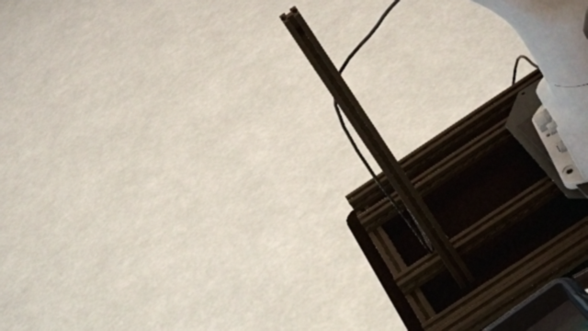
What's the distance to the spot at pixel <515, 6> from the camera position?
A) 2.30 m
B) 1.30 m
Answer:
B
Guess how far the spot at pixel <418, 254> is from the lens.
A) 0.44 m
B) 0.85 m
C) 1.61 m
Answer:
C
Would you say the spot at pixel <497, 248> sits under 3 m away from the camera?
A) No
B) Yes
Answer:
B
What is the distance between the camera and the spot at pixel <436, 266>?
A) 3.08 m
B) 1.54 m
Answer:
B
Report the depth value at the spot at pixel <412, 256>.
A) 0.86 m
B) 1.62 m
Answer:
B
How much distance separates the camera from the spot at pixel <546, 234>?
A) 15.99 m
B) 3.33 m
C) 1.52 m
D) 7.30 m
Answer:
C
